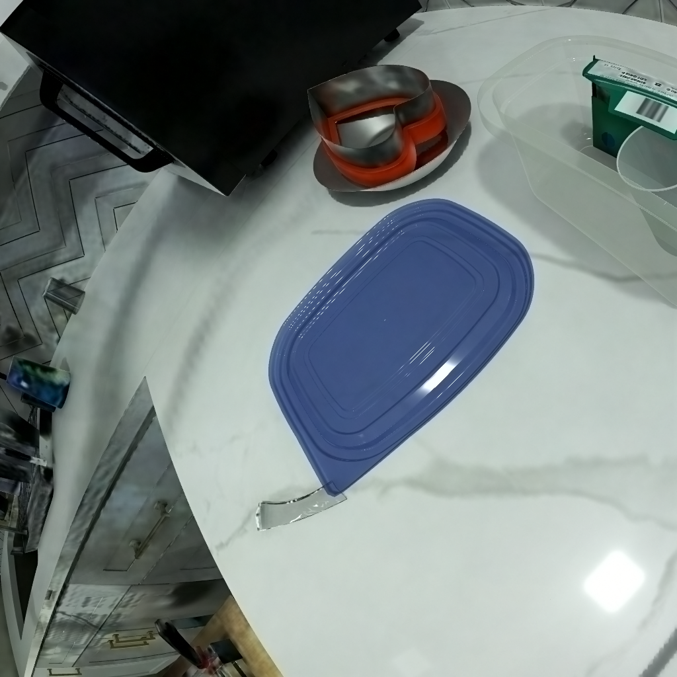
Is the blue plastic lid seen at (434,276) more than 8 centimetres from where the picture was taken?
yes
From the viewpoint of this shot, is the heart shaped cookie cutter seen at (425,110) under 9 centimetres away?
no
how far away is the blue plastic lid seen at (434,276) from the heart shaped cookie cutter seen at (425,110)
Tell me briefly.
Around 12.8 centimetres, point to point.
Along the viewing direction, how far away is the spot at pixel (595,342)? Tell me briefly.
Around 12.9 centimetres.
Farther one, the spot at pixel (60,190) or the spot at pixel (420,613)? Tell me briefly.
The spot at pixel (60,190) lies farther out.
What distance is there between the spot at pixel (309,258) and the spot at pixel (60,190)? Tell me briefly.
Close to 80.9 centimetres.
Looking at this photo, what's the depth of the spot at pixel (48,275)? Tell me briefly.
Looks like 69.3 centimetres.
